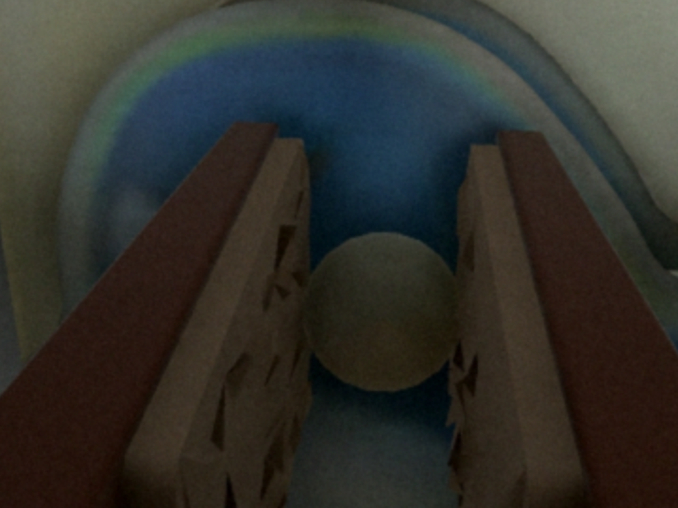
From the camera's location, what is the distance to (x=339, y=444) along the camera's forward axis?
0.078 metres

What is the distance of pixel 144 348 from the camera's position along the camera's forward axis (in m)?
0.038

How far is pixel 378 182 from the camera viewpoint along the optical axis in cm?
7.5

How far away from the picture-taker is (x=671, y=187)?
80mm

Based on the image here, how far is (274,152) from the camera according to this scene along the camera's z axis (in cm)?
6.3

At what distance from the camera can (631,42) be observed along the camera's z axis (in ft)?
0.252

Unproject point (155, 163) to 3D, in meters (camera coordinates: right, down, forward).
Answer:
(-0.016, -0.008, 0.077)

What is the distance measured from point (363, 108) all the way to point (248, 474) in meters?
0.038

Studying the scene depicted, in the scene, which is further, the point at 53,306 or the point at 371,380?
the point at 53,306

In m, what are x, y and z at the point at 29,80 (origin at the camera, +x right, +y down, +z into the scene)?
(-0.030, -0.017, 0.086)

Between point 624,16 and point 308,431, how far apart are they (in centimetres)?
4.6

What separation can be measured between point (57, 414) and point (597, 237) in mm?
29

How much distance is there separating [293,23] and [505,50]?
21 millimetres

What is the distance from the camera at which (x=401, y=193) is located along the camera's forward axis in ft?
0.246

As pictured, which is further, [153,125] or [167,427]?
[153,125]

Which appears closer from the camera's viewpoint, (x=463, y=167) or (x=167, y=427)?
(x=167, y=427)

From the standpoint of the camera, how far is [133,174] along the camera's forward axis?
0.077 metres

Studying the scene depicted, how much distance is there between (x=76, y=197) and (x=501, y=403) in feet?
0.167

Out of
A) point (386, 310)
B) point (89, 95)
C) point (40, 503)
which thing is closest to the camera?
point (40, 503)

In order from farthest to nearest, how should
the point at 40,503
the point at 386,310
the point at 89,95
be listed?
the point at 89,95 > the point at 386,310 > the point at 40,503

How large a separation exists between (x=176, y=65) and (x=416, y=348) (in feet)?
0.104

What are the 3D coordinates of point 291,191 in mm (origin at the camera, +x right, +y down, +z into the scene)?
(-3, -4, 61)

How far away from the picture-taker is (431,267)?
65mm
